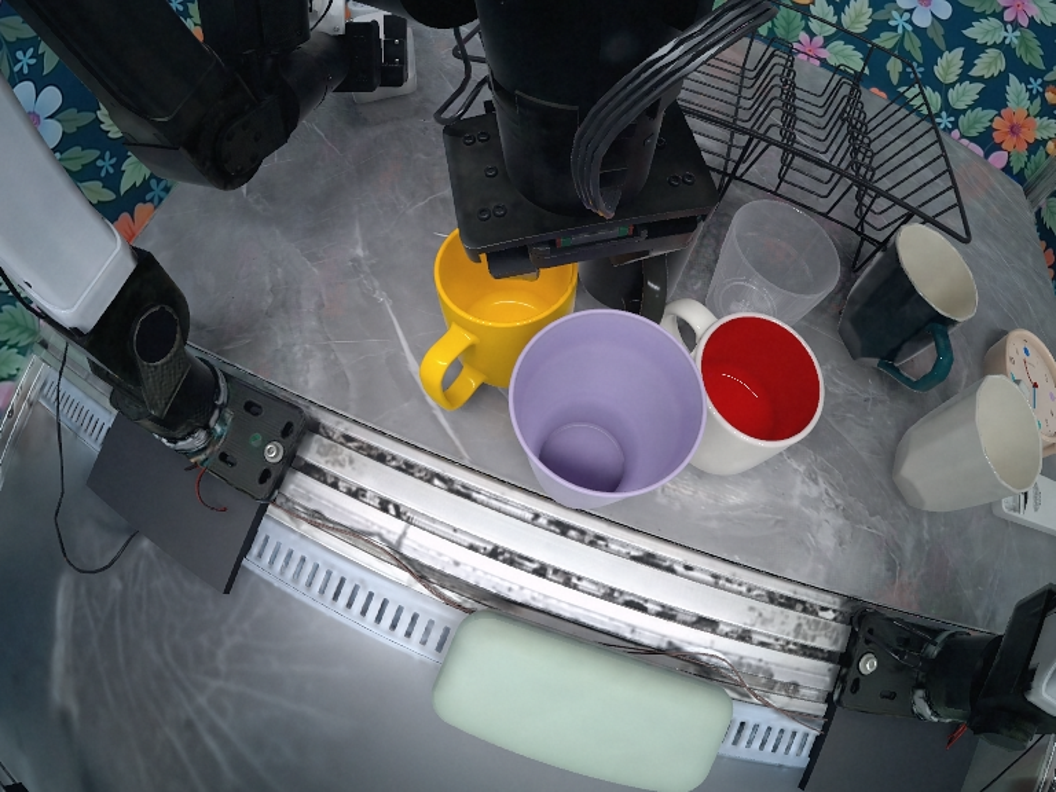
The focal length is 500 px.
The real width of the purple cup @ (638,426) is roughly nine centimetres.
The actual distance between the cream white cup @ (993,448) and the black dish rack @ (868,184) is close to twenty-two centimetres.
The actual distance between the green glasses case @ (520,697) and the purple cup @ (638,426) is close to seventeen centimetres.
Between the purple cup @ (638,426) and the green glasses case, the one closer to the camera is the green glasses case.
